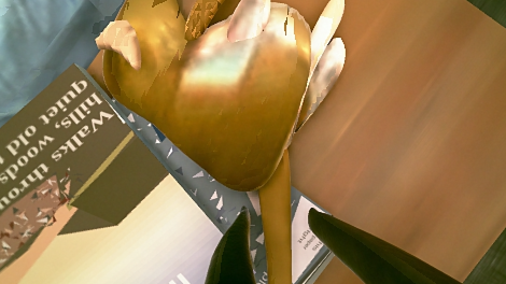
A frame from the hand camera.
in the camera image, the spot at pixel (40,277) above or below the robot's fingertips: Below
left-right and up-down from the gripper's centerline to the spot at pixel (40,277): 9.0 inches left and 2.5 inches down
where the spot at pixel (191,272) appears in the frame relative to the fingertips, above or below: Below
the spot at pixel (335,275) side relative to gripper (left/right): Right
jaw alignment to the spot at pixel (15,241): 9.9 inches left and 1.1 inches down
